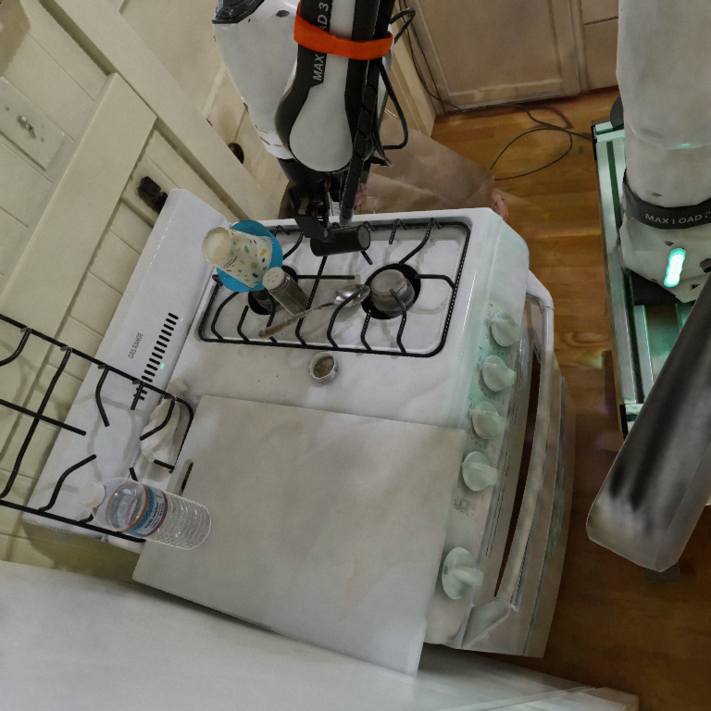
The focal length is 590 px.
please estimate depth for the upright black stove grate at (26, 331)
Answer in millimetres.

approximately 791 millimetres

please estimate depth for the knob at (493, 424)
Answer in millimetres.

approximately 798 millimetres

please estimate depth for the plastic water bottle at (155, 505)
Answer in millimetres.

approximately 739 millimetres

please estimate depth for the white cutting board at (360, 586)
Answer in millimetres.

approximately 708 millimetres

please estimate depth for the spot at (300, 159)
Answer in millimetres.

approximately 582 millimetres

